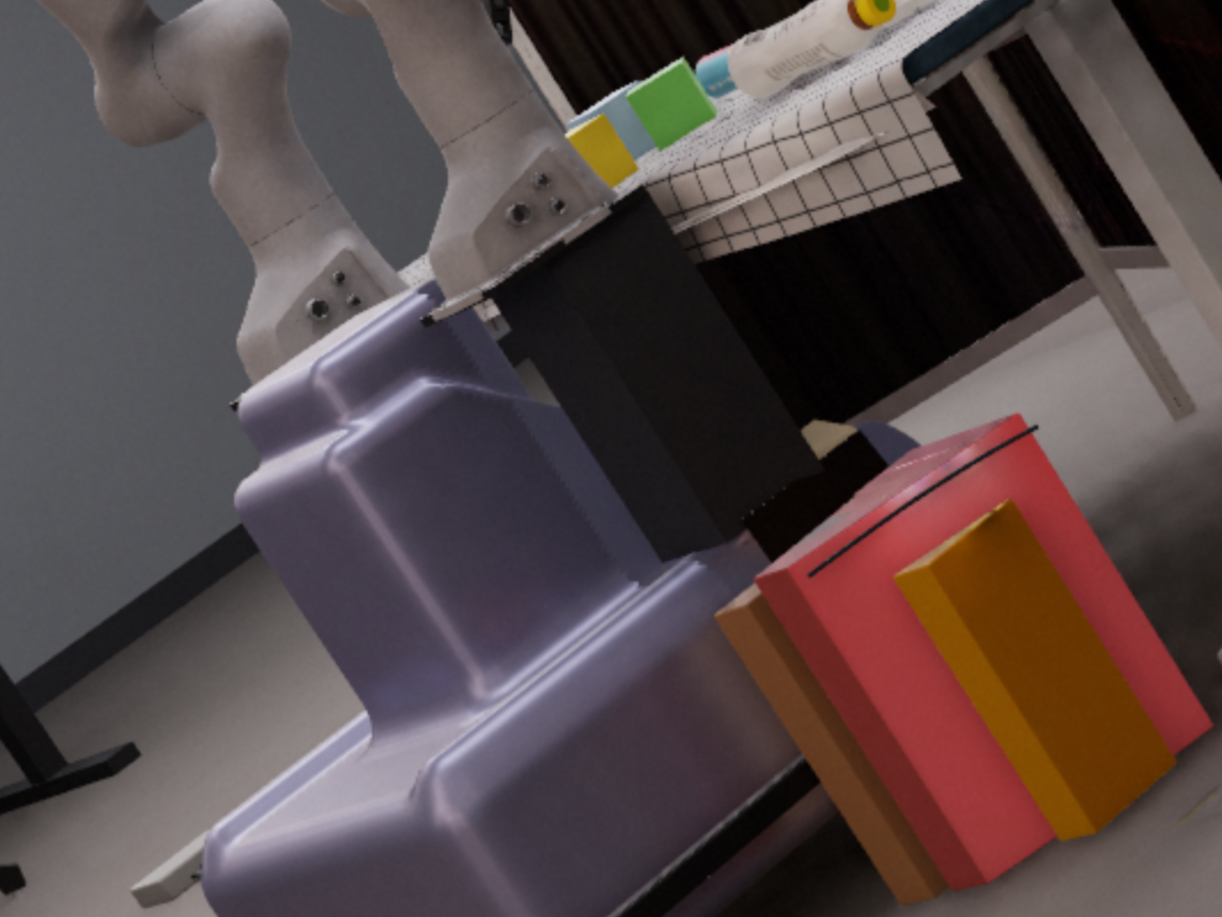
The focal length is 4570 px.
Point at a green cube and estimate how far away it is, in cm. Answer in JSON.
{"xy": [662, 109], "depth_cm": 486.0}
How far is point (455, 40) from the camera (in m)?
4.481
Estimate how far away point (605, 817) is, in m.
4.427
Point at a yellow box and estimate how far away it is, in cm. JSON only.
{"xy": [1011, 614], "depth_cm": 437.6}
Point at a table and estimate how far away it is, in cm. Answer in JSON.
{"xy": [936, 47], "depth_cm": 430.6}
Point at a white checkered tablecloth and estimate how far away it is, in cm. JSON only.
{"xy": [809, 141], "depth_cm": 441.3}
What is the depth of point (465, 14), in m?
4.484
